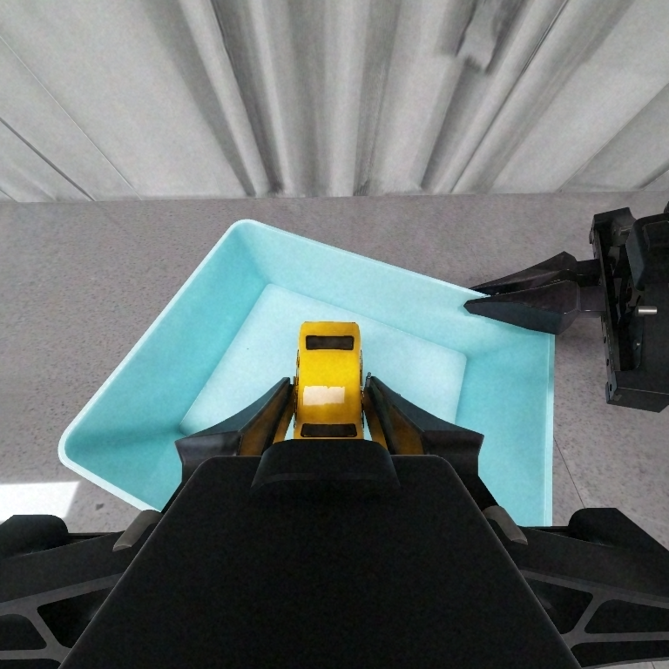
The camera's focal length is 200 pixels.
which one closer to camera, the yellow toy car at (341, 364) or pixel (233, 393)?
the yellow toy car at (341, 364)
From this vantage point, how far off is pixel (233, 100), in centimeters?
28.4 cm
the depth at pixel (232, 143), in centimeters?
32.4 cm
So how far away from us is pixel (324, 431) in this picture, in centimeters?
11.7 cm
